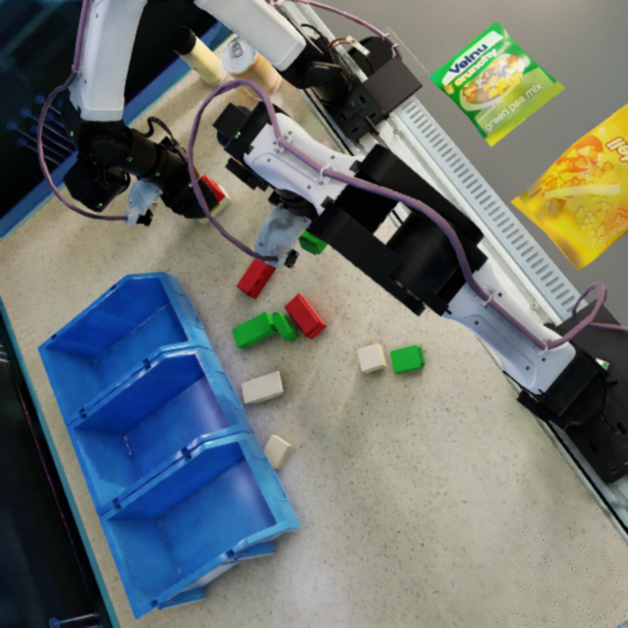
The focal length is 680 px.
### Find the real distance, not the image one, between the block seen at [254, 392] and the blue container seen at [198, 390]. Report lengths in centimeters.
I'd say 12 centimetres.

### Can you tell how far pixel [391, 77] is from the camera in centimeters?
Estimated at 107 centimetres.

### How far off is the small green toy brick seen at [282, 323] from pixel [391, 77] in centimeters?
I get 42 centimetres.

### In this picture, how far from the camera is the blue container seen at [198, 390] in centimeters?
Close to 109 centimetres.

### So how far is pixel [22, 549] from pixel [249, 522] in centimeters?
I'd say 36 centimetres.

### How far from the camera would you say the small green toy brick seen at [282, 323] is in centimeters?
102 centimetres.

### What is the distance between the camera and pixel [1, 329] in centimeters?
About 134 centimetres from the camera.

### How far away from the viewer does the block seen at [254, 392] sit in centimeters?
Roughly 102 centimetres.

